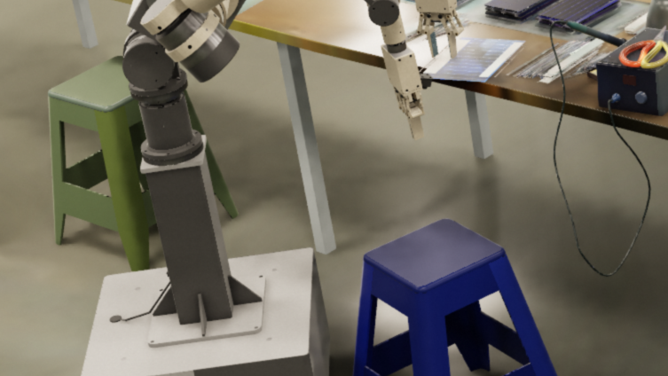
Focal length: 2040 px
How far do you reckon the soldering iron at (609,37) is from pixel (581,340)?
0.88 m.

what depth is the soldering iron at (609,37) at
4.25 m.

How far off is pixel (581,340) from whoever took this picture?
4.81 m.

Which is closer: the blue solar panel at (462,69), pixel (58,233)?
The blue solar panel at (462,69).

